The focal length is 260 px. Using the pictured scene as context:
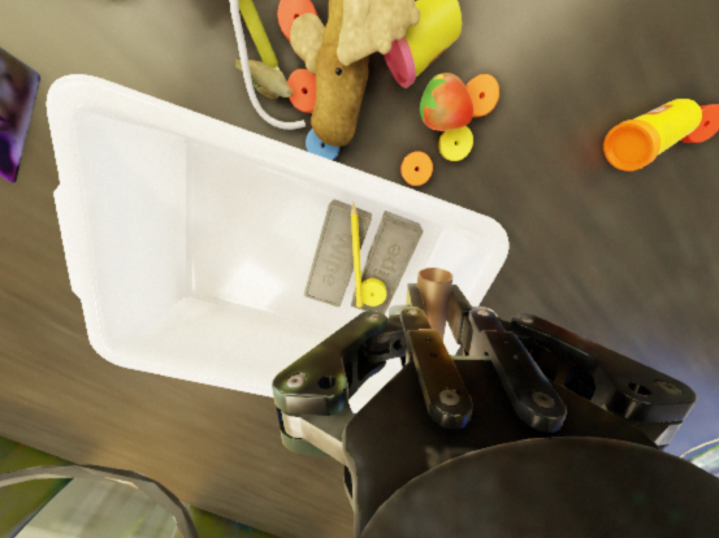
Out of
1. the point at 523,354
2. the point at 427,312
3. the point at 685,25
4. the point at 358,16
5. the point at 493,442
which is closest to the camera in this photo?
the point at 493,442

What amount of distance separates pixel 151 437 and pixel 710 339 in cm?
99.7

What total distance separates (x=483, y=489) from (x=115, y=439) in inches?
29.89

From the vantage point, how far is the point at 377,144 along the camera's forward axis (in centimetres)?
29.0

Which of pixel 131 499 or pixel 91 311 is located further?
pixel 131 499

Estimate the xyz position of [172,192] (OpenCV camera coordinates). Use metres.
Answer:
(-0.197, -0.080, 0.309)

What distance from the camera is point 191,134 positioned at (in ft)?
0.68

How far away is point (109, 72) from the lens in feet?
0.94

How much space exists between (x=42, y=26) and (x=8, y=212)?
21.2 cm

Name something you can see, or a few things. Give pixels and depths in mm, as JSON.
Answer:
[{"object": "yellow cylinder", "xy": [418, 56], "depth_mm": 224}, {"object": "brown plush toy", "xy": [366, 1], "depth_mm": 197}, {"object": "gray block", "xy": [332, 241], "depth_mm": 305}, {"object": "red toy", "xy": [441, 98], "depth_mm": 230}]

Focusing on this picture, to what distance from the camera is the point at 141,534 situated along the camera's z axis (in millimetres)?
1202

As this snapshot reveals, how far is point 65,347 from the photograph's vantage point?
1.440 feet

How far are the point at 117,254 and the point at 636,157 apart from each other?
518 mm

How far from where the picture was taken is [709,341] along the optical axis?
35.7 cm

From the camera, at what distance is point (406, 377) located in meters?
0.08

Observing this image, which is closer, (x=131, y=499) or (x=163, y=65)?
(x=163, y=65)

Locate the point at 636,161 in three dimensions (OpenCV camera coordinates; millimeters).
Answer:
(286, -108, 247)

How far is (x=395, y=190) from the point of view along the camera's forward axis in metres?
0.21
